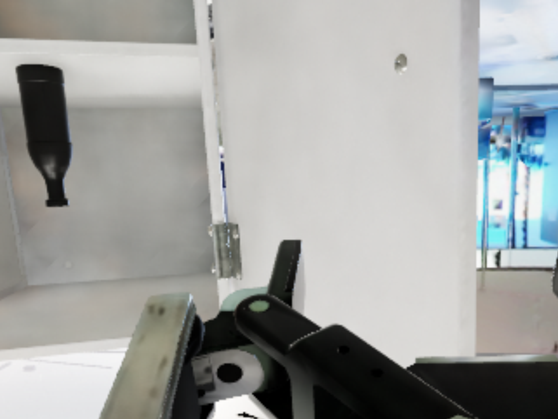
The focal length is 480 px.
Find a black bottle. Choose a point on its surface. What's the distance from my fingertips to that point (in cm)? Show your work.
Where the fingertips would meet: at (423, 243), depth ≈ 17.1 cm
Black bottle: at (46, 119), depth ≈ 37.0 cm
Ahead = object depth − fingertip depth = 37.0 − 17.1 = 19.9 cm
Right of the fingertips ≈ -25.6 cm
Down from the fingertips ≈ -10.5 cm
Distance = √(ahead² + right² + down²) = √(19.9² + (-25.6)² + (-10.5)²) = 34.1 cm
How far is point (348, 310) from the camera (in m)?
0.257
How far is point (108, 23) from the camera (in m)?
0.586
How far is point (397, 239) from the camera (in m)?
0.215
